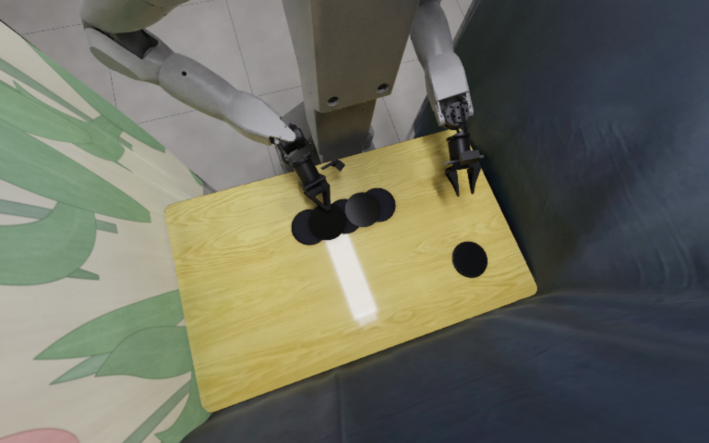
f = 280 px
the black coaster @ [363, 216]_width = 11.3 centimetres
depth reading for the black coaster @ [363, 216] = 88.2 centimetres
